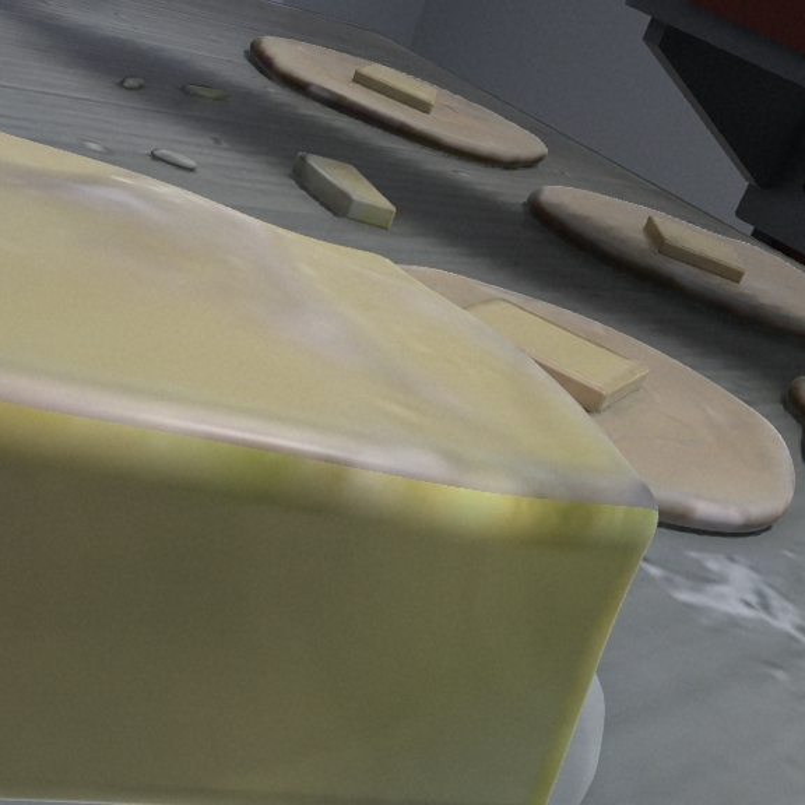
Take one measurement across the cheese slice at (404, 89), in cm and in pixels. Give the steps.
True size ≈ 3.0 cm
Endpoints: (356, 68), (434, 103)
Size in the image = √((434 - 356)² + (103 - 68)²) = 85 px
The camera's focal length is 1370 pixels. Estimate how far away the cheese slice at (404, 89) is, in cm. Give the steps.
Depth = focal length · true size / size in the image = 1370 · 3.0 / 85 = 48.4 cm
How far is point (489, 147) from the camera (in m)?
0.461
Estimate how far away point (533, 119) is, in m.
0.599
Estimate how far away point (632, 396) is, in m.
0.274
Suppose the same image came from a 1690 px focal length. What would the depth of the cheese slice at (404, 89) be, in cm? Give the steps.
Depth = focal length · true size / size in the image = 1690 · 3.0 / 85 = 59.6 cm
